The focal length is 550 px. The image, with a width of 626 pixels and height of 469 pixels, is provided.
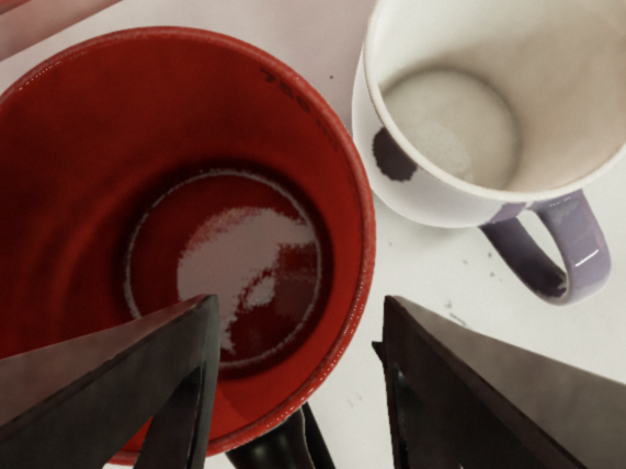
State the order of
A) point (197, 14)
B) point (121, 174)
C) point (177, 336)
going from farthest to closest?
1. point (197, 14)
2. point (121, 174)
3. point (177, 336)

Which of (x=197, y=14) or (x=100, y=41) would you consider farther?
(x=197, y=14)

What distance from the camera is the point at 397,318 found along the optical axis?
8.8cm

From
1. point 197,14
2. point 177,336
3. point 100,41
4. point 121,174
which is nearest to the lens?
point 177,336

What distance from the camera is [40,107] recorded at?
0.140 metres

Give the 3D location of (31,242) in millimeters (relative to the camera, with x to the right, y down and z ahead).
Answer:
(-84, 2, 164)

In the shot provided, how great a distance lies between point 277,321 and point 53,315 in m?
0.089

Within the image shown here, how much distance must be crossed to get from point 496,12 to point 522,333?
0.433 feet

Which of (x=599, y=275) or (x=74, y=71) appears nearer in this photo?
(x=74, y=71)

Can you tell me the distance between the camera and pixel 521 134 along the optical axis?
0.780 feet

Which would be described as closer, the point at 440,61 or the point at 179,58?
the point at 179,58

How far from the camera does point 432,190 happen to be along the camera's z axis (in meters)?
0.166

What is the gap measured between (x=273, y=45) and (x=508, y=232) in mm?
134

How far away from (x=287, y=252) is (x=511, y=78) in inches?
4.76

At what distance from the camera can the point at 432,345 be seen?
65 millimetres

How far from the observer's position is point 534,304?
0.237 meters

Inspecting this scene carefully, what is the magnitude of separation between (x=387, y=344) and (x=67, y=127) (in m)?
0.113

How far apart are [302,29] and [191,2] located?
0.176ft

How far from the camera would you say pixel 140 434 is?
134 mm

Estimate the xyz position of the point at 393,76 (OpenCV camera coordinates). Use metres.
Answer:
(0.035, -0.069, 0.237)

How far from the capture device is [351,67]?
251 mm

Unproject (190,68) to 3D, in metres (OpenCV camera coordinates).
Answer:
(-0.034, -0.046, 0.150)

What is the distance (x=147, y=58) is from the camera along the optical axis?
14.3cm
